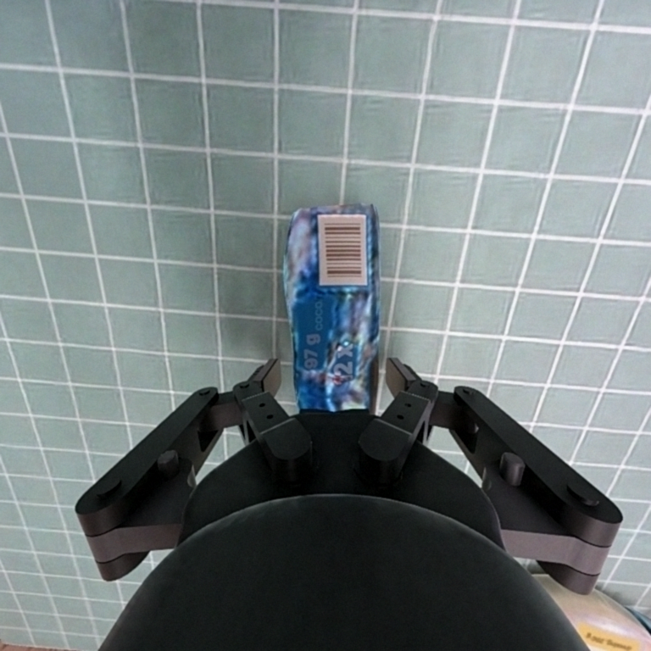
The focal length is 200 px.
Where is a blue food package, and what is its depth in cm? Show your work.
Pixel: (332, 287)
Edges: (287, 308), (379, 308)
Size in pixels = 379 - 287 = 92 px
Physical size ≈ 5.6 cm
Depth = focal length × physical size / size in pixels = 200 × 5.6 / 92 = 12.2 cm
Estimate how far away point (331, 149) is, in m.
0.14
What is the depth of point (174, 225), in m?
0.15
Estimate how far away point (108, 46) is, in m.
0.12
